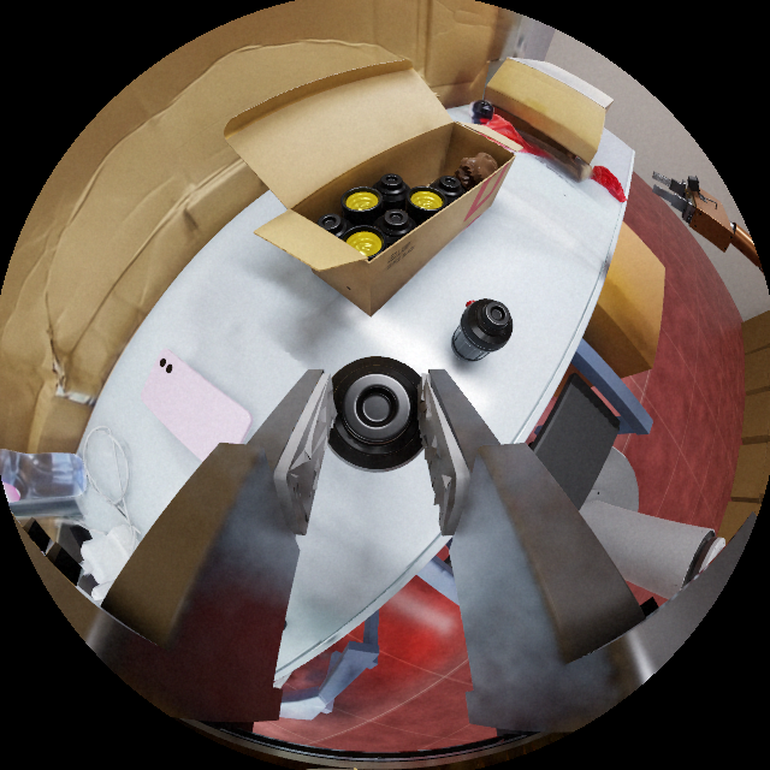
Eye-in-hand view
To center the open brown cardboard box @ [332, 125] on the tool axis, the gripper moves 0.038 meters left and 0.163 meters up.
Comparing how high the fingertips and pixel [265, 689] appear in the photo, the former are higher.
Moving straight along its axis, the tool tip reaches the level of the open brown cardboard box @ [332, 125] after 0.153 meters.
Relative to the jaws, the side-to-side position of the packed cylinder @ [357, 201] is 0.019 meters left.
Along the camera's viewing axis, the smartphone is 0.210 meters out.
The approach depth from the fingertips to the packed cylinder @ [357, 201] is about 0.178 meters.
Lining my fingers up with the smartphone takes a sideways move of 0.181 meters left.
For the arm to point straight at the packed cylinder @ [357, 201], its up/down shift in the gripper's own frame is 0.095 meters up.
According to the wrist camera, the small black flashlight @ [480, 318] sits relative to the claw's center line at 0.003 meters up.
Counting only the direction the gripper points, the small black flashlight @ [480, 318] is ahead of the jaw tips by 0.110 meters.
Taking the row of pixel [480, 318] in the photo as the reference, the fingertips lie below it.
